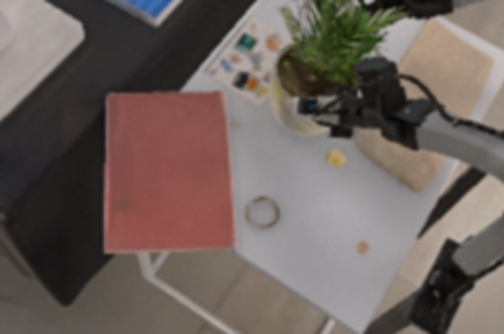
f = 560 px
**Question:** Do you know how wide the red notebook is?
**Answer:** 10.2 inches

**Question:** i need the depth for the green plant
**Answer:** 46.3 inches

